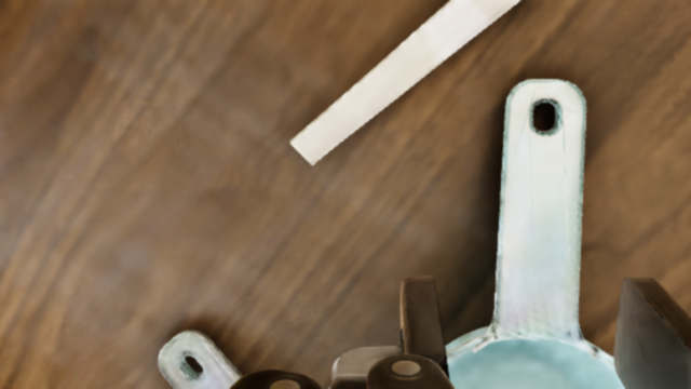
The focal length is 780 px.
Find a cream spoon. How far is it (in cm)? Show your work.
Position in the image: (429, 54)
Edge pixels: (391, 54), (414, 84)
Span in pixels = √((414 − 391)² + (84 − 54)²) = 38 px
Real span ≈ 1.1 cm
Distance from the camera = focal length × real span / span in pixels = 780 × 1.1 / 38 = 22.6 cm
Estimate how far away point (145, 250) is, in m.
0.255
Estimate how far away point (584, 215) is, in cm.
24.3
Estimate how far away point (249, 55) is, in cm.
22.7
